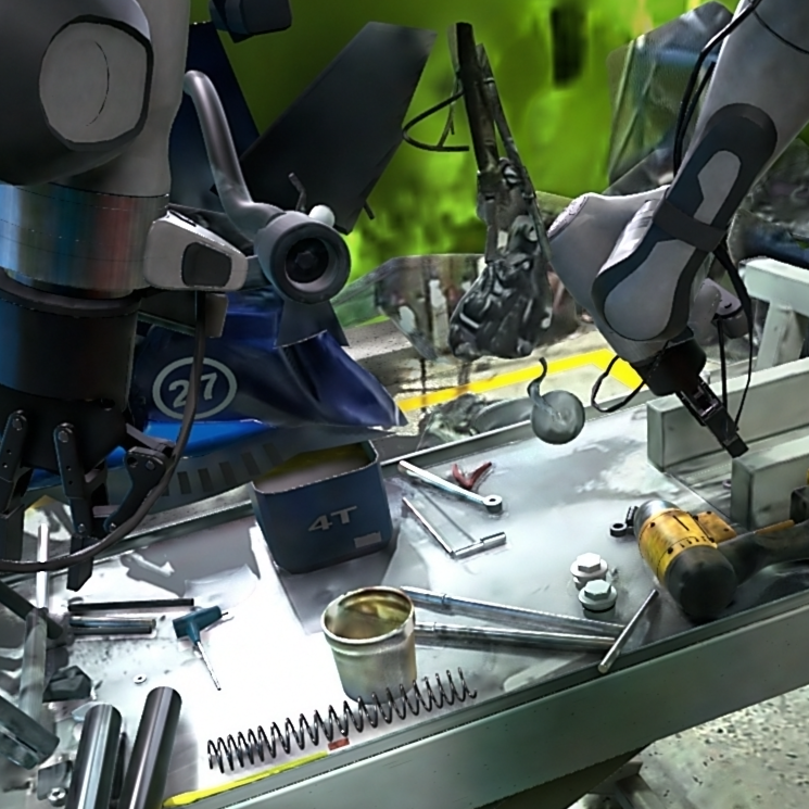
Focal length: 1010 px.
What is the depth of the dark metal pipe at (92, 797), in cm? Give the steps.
Physical size ≈ 3.6 cm
Edge pixels: (67, 793), (109, 801)
Size in pixels = √((109 − 67)² + (801 − 793)²) = 43 px
Distance from the camera = focal length × physical size / size in pixels = 1010 × 3.6 / 43 = 84.6 cm
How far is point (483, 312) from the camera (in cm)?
96.2
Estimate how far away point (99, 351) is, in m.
0.512
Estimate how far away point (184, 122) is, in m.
1.028
